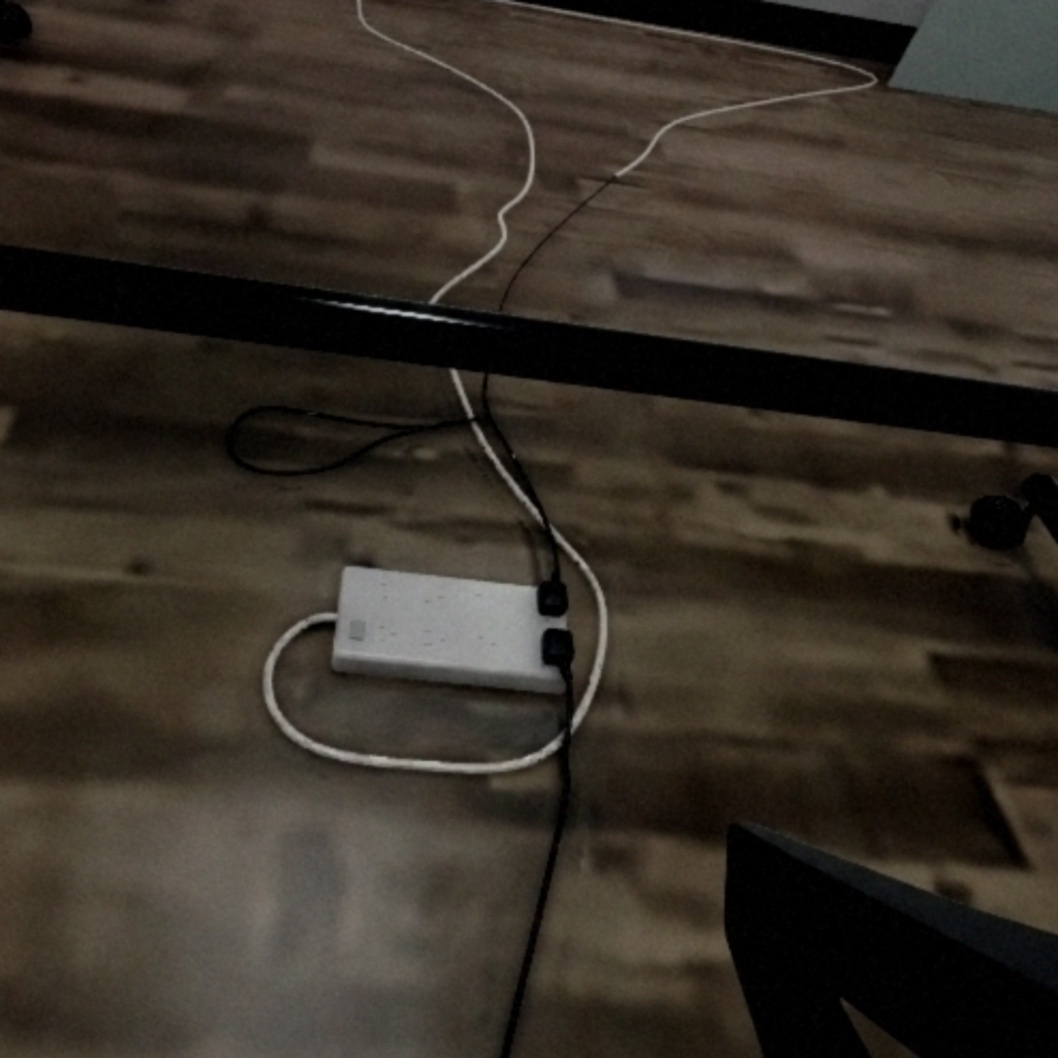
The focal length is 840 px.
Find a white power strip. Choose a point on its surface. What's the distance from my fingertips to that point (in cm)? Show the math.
Where the fingertips would meet: at (350, 885), depth ≈ 10.0 cm
White power strip: at (454, 610), depth ≈ 73.5 cm
Forward = object depth − fingertip depth = 73.5 − 10.0 = 63.5 cm
Right of the fingertips ≈ 3.9 cm
Down from the fingertips ≈ 12.0 cm
Total distance = √(forward² + right² + down²) = √(63.5² + 3.9² + 12.0²) = 64.7 cm
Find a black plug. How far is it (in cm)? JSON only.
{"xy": [548, 601], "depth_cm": 73.1}
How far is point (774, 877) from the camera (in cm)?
8.6
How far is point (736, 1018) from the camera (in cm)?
57.2
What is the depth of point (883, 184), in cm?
160.6
